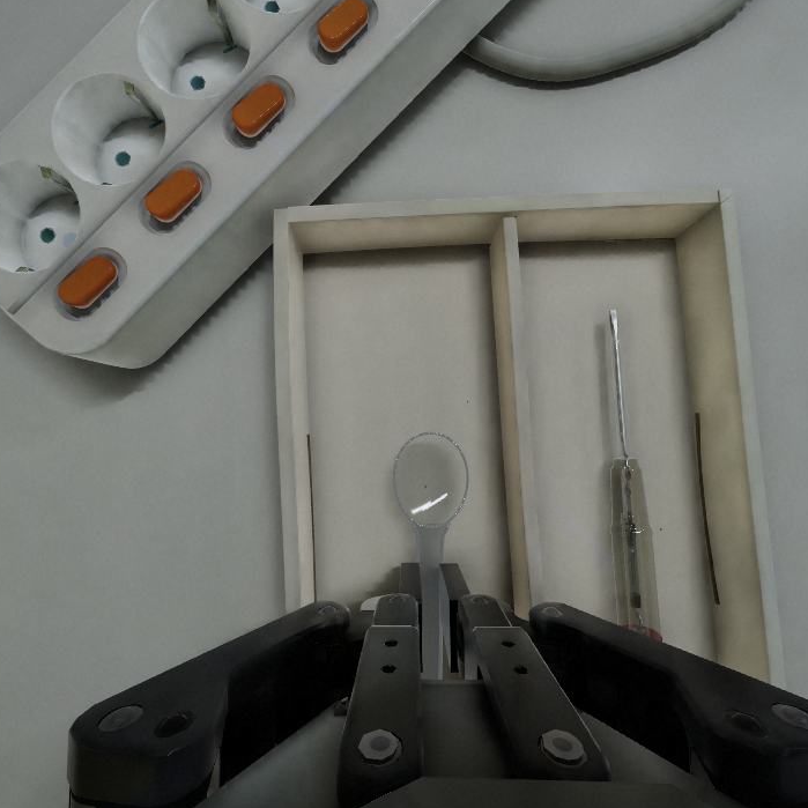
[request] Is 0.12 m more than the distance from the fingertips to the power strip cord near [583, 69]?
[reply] Nope.
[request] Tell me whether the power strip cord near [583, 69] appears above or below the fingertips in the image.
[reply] Above.
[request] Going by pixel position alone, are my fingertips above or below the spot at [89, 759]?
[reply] Above.
